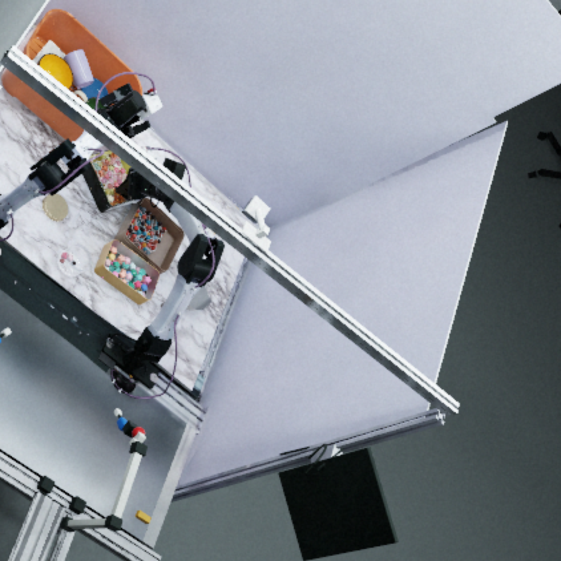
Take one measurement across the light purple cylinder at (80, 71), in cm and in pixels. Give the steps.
Real size ≈ 11.0 cm
Edges: (72, 51), (86, 86)
Size in pixels = √((86 − 72)² + (86 − 51)²) = 38 px
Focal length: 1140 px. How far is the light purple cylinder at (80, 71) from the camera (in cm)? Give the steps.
Depth = focal length × real size ÷ size in pixels = 1140 × 11.0 ÷ 38 = 330.0 cm
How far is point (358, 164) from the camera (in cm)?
358.1
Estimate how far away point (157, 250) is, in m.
3.57
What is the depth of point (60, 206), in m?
3.35
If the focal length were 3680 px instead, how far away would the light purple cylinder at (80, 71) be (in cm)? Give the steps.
Depth = focal length × real size ÷ size in pixels = 3680 × 11.0 ÷ 38 = 1065.3 cm
